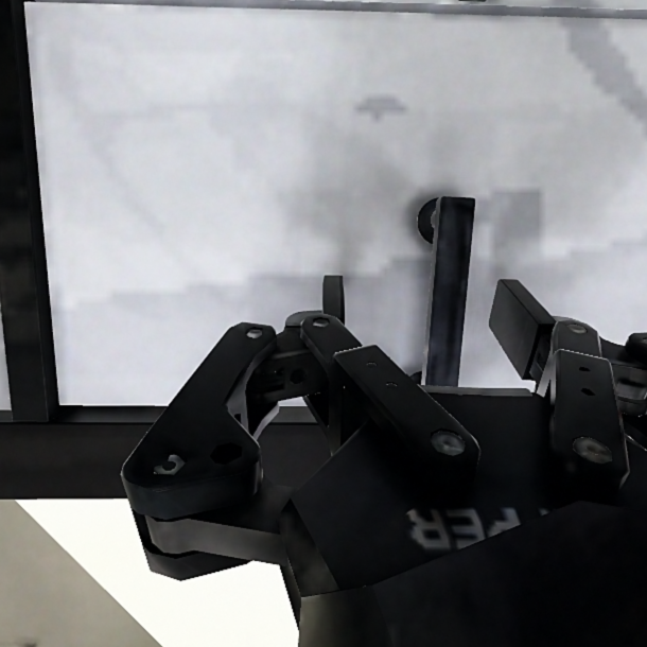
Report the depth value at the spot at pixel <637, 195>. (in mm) 178 mm
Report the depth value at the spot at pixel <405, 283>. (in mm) 182 mm
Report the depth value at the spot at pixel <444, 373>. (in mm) 156 mm
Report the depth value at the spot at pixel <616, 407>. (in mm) 83 mm
